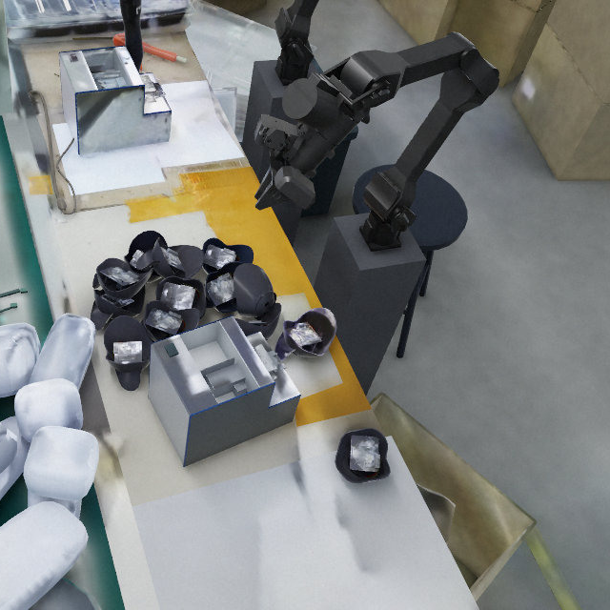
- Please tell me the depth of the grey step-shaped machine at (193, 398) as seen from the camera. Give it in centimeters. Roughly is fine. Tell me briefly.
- About 104 centimeters from the camera.
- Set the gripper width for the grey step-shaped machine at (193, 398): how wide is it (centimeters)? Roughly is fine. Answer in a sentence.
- I'd estimate 20 centimeters.
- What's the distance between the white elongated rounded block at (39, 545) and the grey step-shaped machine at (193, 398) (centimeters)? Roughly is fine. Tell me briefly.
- Just about 26 centimeters.
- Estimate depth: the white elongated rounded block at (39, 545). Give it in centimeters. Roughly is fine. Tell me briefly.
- 93 centimeters from the camera.
